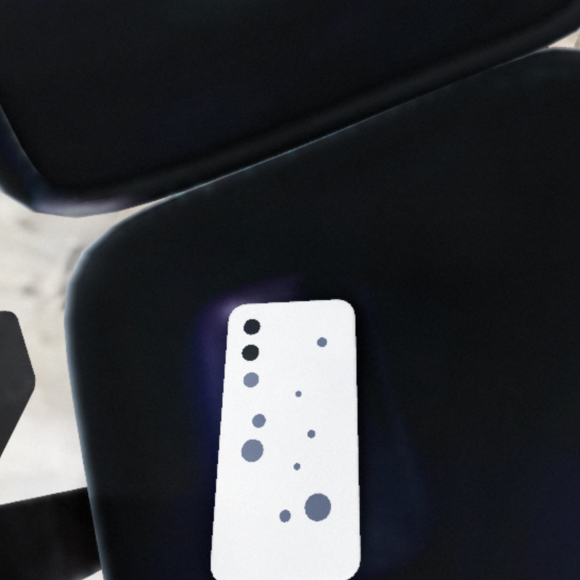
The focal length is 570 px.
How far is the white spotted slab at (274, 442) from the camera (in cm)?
33.0
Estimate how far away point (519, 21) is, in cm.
43.2
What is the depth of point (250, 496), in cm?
31.5
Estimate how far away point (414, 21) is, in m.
0.40
